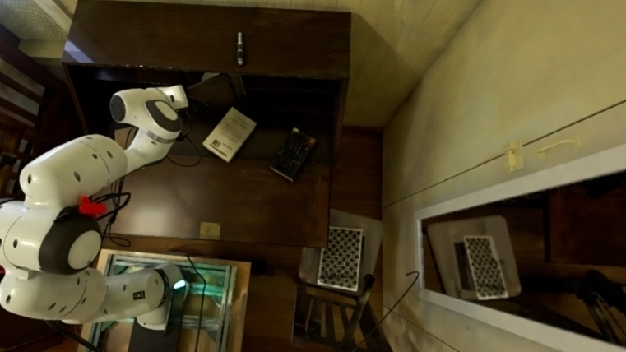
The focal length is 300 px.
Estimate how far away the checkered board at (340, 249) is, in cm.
138.5
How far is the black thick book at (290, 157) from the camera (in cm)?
124.5
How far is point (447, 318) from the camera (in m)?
1.087
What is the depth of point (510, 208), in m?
0.777
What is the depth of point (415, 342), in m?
1.335
